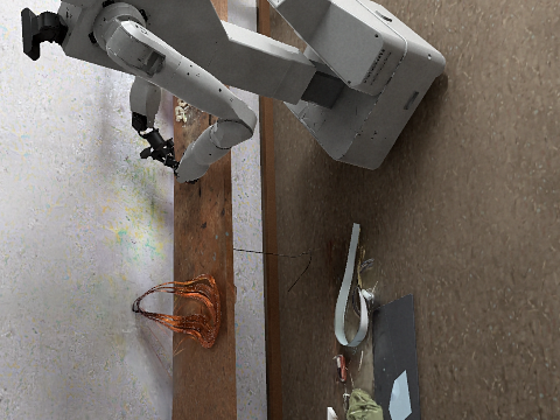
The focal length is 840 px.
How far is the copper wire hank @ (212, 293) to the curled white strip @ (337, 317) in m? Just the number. 0.5
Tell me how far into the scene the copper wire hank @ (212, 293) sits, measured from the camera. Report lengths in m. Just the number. 3.0
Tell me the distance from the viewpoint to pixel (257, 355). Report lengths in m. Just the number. 3.6
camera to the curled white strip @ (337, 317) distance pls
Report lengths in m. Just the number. 3.2
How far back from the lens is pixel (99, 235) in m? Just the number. 3.2
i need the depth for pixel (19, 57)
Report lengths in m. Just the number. 3.2
